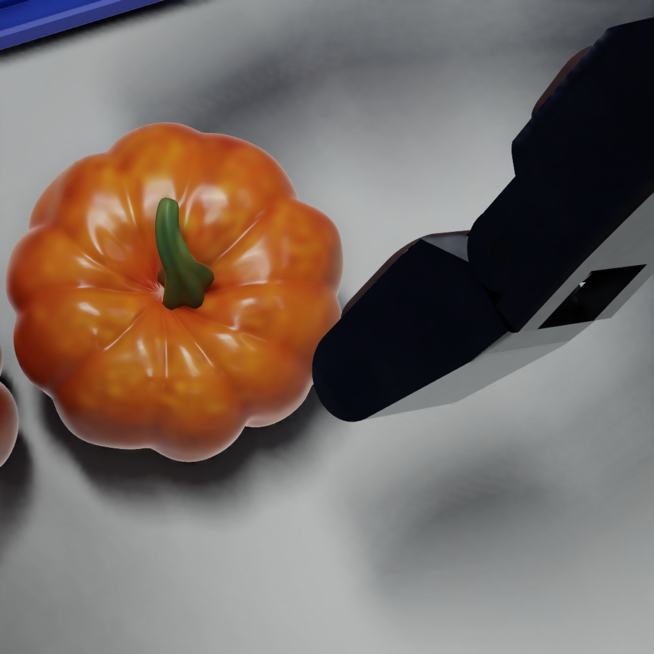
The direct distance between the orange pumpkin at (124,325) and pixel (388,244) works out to 0.095 m.
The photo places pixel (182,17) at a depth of 0.655 m.
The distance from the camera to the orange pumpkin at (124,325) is 0.566 m.
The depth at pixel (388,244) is 0.633 m.
